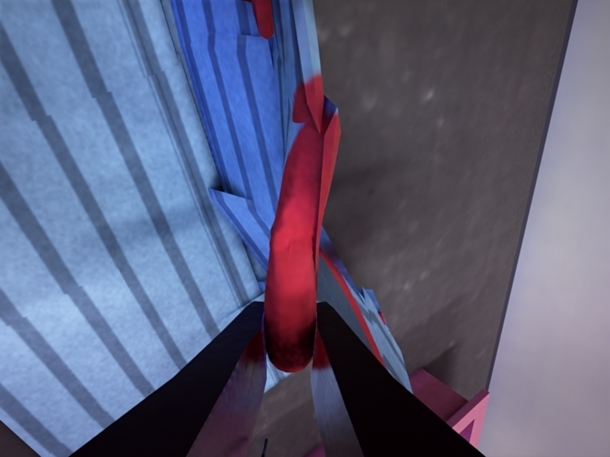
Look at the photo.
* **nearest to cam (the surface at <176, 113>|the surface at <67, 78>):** surface at <67, 78>
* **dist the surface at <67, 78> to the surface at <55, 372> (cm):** 14.4
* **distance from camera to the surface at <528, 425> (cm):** 66.6
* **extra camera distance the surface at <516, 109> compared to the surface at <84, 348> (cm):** 21.7
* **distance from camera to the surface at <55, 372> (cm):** 22.8
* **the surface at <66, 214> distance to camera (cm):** 20.3
